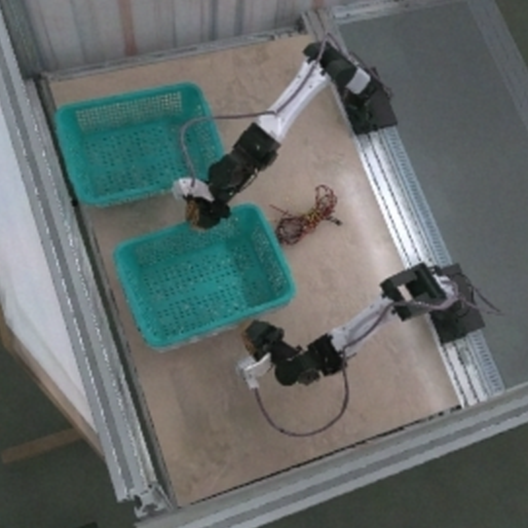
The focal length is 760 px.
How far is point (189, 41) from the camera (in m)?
2.093
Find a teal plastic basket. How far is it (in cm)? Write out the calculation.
Pixel: (143, 312)
Edges: (126, 300), (279, 245)
Apparent size = sqrt((279 - 126)^2 + (300 - 245)^2) = 163 px
Physical size ≈ 36.0 cm
Depth = focal length * physical size / apparent size = 760 * 36.0 / 163 = 167.9 cm
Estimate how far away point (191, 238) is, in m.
1.806
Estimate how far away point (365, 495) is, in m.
2.530
